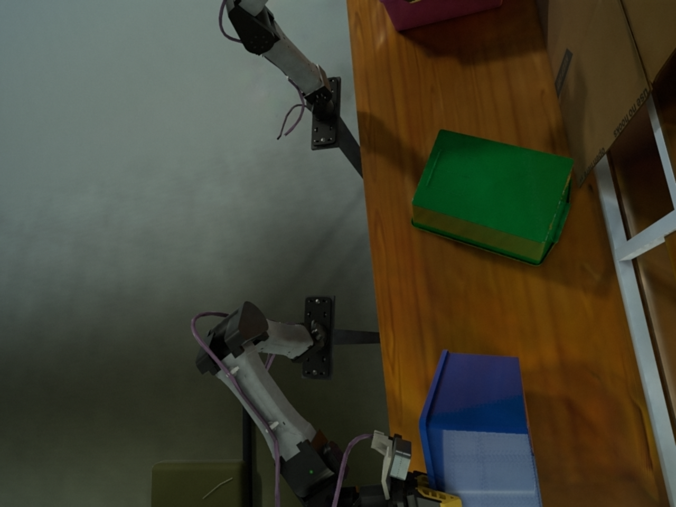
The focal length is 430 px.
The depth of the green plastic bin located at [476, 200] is 89.3cm.
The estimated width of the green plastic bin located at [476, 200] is 33.9cm.
